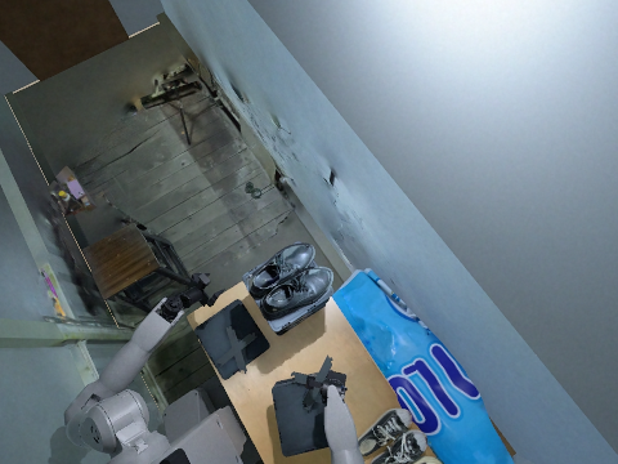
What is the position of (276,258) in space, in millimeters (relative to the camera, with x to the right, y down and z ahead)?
(-117, 95, 1272)

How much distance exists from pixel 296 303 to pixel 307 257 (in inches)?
6.84

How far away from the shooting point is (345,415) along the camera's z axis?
1.073m

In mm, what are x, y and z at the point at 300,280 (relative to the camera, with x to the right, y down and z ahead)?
(-30, 171, 1262)

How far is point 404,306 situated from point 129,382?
1.201 m

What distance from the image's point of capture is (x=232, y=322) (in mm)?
1608

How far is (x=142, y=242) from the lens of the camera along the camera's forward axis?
6.215 ft

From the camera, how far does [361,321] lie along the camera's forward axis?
1.728 m

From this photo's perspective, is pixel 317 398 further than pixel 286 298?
Yes

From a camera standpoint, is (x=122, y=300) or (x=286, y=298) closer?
(x=286, y=298)

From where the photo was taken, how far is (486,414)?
4.779 ft

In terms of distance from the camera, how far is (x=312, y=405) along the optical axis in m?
1.366

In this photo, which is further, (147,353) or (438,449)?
(438,449)

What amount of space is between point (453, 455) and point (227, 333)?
3.374 feet

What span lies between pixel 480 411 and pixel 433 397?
181 millimetres

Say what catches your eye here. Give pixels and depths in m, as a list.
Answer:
- black low-top sneaker [401,419]: 1.481 m
- wooden stool [119,273]: 1.843 m
- black leather shoe [254,285]: 1.240 m
- dark tray [241,321]: 1.611 m

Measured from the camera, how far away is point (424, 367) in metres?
1.569

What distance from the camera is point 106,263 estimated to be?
1.858 meters
